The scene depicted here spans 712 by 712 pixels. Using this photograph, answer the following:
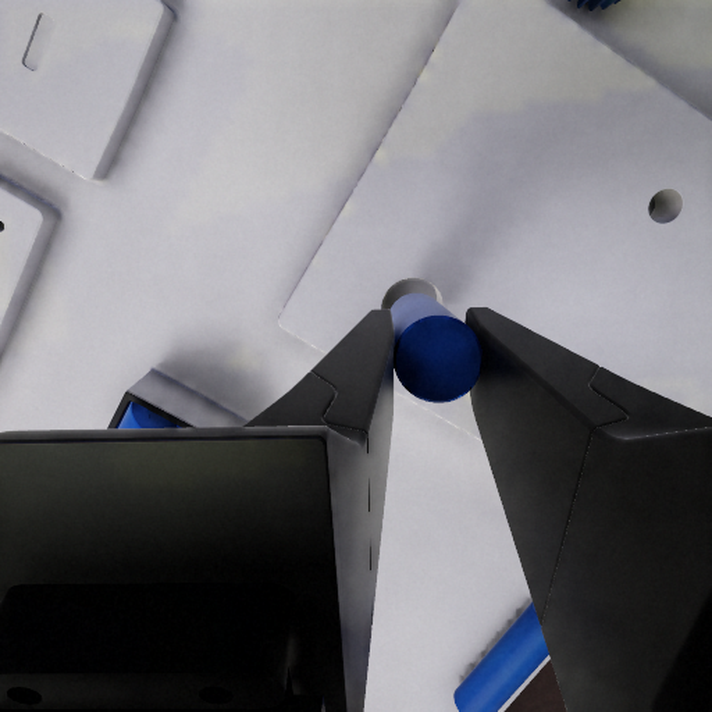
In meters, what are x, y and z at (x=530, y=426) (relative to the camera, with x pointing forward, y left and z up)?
(0.074, -0.025, -0.010)

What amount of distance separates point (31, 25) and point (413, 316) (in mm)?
129

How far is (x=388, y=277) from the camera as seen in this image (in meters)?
0.148

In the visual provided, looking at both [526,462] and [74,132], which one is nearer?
[526,462]

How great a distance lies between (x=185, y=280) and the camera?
6.41 inches

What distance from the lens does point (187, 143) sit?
0.498 ft

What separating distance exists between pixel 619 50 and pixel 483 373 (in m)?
0.112

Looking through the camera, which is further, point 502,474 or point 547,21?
point 547,21

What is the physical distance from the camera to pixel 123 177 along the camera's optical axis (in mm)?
155

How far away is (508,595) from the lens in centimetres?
19.3

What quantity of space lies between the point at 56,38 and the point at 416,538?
186mm

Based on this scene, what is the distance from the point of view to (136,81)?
0.140m

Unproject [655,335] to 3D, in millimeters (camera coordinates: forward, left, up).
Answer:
(151, -86, 6)

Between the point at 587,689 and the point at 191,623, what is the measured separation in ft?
0.171

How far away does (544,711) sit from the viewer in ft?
0.711

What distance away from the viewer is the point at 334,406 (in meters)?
0.064

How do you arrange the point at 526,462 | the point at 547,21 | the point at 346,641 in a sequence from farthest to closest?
the point at 547,21 > the point at 526,462 > the point at 346,641
